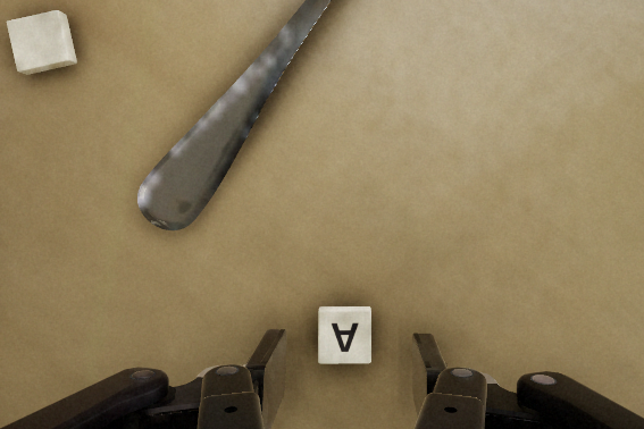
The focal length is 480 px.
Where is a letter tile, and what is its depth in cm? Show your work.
Pixel: (344, 345)
Endpoints: (344, 306), (344, 362)
Apparent size = 362 - 306 = 56 px
True size ≈ 1.9 cm
Depth = focal length · true size / apparent size = 480 · 1.9 / 56 = 16.3 cm
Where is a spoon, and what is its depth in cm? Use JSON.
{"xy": [212, 135], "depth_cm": 17.3}
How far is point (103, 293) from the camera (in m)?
0.175
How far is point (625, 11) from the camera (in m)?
0.183
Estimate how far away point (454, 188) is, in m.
0.180
